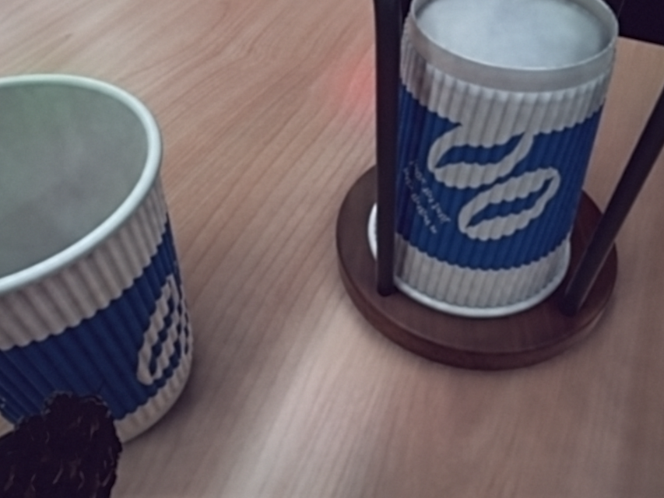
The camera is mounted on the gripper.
The gripper is lined up with the surface at <362, 92> once it moves 0.4in to the left and 0.0in up.
Along the gripper's pointing direction, the surface at <362, 92> lies ahead of the fingertips by 9.4in.
With the gripper as reference, the brown round cup holder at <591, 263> sits to the right.
The surface at <54, 182> is located 5.4in from the end effector's fingertips.
